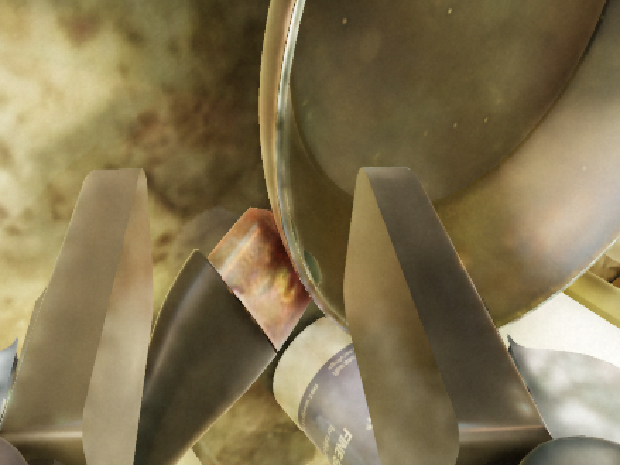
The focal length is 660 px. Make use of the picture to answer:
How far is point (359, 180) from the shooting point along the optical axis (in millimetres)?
80

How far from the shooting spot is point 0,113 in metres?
0.136

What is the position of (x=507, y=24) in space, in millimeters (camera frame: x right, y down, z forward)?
(63, -68, 220)

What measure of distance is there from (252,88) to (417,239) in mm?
119

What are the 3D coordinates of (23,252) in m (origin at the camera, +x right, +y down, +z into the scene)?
(-0.071, 0.005, 0.157)

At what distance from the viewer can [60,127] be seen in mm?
146

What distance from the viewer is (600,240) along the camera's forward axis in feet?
0.851

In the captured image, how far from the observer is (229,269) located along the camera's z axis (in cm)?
15.3

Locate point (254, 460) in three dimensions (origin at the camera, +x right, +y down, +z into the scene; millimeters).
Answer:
(-23, 89, 269)

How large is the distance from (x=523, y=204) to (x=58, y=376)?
23.5 cm

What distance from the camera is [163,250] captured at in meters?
0.185

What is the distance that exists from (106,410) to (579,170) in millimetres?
244

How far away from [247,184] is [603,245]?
5.57 inches

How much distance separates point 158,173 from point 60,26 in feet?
0.158

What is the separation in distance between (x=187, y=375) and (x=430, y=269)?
0.099 m

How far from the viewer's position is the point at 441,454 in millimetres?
54

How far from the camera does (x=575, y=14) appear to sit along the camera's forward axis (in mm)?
241

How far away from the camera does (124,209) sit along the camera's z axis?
0.066 m
